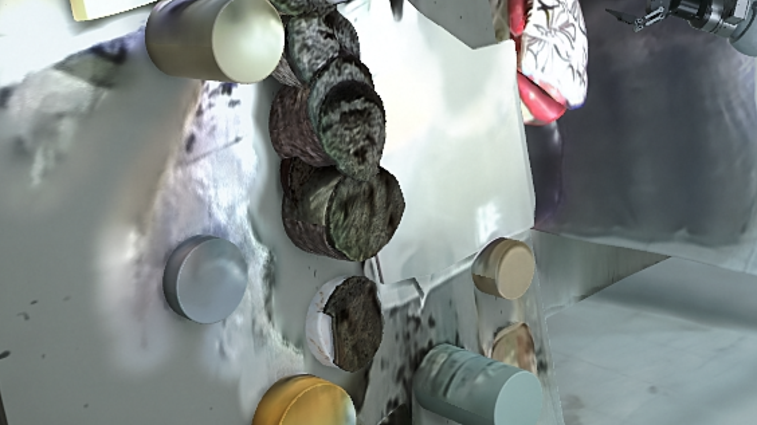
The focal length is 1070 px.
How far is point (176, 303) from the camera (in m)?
2.021
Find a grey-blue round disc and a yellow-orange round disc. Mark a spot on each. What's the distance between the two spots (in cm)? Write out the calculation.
Grey-blue round disc: pixel (203, 275), depth ≈ 203.8 cm
Yellow-orange round disc: pixel (310, 405), depth ≈ 219.6 cm
Difference in the image plane ≈ 35.6 cm
Depth difference = 219.6 − 203.8 = 15.8 cm
Straight-line distance = √(difference in the image plane² + depth difference²) = √(35.6² + 15.8²) = 38.9 cm
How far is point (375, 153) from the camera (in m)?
2.174
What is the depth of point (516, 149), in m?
2.617
